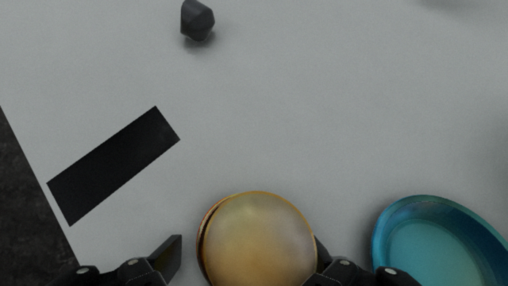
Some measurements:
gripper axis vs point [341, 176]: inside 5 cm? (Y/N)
N
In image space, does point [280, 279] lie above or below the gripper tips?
Point [280, 279] appears below the gripper tips in the photo.
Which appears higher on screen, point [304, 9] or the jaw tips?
In the picture, point [304, 9] appears higher than the jaw tips.
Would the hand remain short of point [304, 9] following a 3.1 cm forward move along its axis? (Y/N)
Y
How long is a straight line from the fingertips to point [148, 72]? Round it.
My estimate: 19 cm.
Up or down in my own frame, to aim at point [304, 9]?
Up, toward point [304, 9].
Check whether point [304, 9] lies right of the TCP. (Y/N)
Y
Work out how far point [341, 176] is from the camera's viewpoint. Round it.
Roughly 16 cm.
